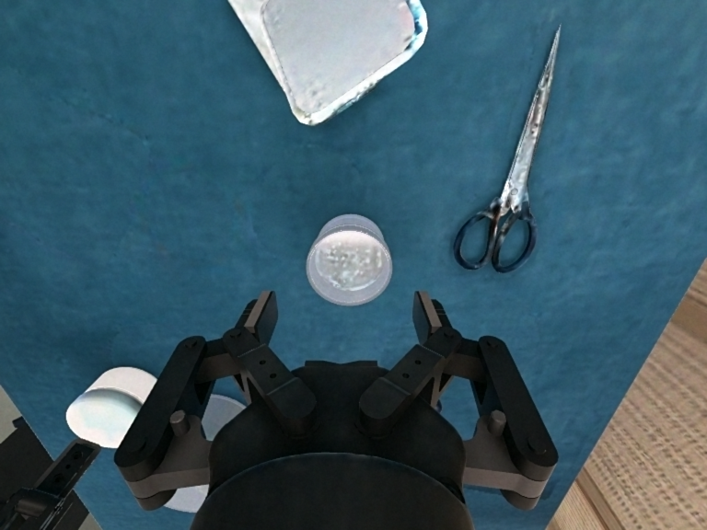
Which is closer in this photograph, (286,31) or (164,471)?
(164,471)

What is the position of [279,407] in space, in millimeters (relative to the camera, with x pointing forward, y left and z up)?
(98, 24, -46)

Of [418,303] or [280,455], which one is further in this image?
[418,303]

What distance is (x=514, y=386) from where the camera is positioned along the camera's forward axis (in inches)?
4.49

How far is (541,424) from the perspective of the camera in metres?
0.10

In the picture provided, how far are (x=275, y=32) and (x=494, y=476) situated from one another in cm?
19.7

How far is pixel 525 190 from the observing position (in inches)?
8.99

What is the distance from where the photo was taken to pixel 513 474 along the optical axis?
94 millimetres

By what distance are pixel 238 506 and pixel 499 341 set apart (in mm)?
119

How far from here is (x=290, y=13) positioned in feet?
0.45

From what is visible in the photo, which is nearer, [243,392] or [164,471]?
[164,471]

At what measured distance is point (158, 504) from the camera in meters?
0.10

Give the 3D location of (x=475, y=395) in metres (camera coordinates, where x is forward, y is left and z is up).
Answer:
(0.137, -0.056, -0.059)

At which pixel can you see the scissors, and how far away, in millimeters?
[516,188], 228 millimeters

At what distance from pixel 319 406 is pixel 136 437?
0.190 feet

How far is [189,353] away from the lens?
0.427 feet

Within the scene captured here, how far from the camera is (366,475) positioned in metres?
0.06
